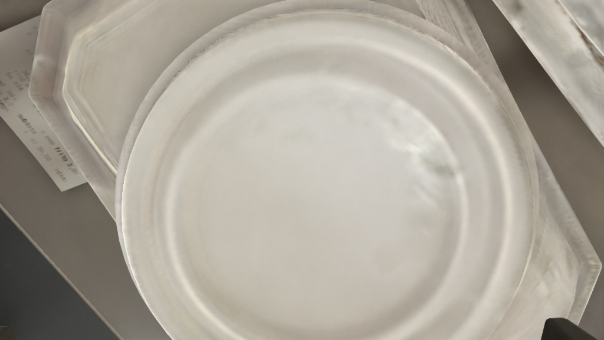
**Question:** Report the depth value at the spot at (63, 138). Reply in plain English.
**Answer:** The spot at (63, 138) appears at a camera distance of 26.4 centimetres.

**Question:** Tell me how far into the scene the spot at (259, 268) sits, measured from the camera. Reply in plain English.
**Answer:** The range from the camera to the spot at (259, 268) is 22.4 centimetres.

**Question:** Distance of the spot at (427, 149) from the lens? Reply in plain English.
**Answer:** The spot at (427, 149) sits 21.1 centimetres from the camera.

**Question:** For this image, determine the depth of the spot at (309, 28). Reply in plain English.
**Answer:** In camera coordinates, the spot at (309, 28) has a depth of 19.7 centimetres.

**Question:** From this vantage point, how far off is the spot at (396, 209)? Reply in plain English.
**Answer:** The spot at (396, 209) lies at roughly 21.7 centimetres from the camera.

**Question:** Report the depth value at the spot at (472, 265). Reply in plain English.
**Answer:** Looking through the camera, the spot at (472, 265) is about 21.9 centimetres away.

